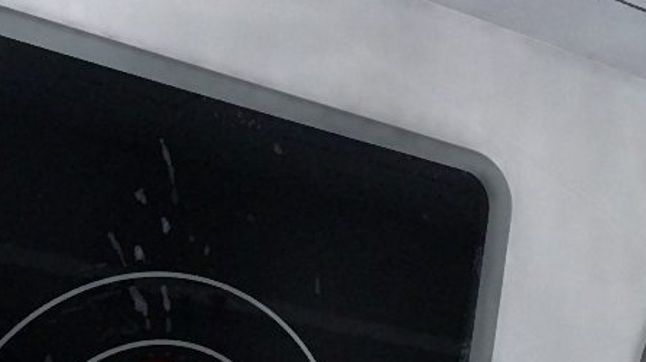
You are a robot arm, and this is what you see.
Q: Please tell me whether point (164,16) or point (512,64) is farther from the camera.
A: point (512,64)
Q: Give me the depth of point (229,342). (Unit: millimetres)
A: 227
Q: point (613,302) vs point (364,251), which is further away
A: point (613,302)
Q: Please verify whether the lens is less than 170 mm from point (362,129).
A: No
